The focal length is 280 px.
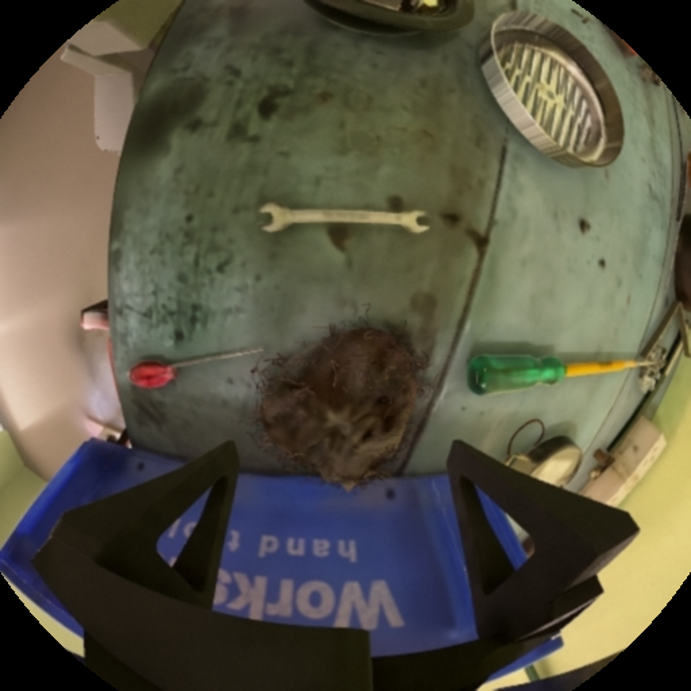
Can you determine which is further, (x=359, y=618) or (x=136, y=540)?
(x=359, y=618)

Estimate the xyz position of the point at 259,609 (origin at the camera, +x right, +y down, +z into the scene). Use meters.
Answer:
(-0.045, 0.138, 0.099)

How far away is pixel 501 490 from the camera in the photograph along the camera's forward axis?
6.6 cm

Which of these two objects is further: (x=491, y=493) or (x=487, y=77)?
(x=487, y=77)

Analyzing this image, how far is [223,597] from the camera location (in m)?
0.101

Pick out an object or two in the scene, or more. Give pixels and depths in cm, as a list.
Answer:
- open end spanner [281, 212]: 13.2 cm
- round metal grille [599, 147]: 10.6 cm

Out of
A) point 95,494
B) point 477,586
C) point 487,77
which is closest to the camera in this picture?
point 477,586

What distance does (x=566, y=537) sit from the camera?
0.038 m

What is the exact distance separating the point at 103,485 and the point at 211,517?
15.7 cm

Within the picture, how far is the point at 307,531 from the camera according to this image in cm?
15.4

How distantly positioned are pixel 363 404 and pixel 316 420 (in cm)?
2.6

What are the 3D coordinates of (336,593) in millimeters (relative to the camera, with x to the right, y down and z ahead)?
(-5, 136, 114)

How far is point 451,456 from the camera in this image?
0.105 meters

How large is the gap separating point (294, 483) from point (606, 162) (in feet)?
1.020

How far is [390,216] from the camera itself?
135 millimetres

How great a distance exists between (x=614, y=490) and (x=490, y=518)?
0.245 m

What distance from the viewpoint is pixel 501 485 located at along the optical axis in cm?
6.7

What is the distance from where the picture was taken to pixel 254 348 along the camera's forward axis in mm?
160
